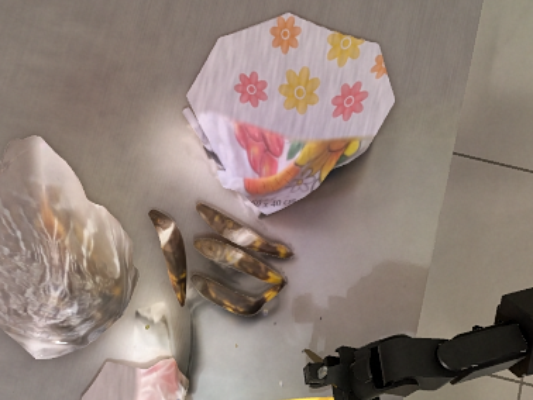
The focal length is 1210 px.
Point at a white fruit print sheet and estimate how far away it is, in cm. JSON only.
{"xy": [268, 103], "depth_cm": 201.5}
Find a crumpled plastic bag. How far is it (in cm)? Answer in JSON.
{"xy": [83, 285], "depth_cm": 188.6}
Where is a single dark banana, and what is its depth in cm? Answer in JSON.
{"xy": [176, 257], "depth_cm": 193.2}
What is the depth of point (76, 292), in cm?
188.1
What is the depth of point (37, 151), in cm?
198.6
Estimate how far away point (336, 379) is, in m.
1.70
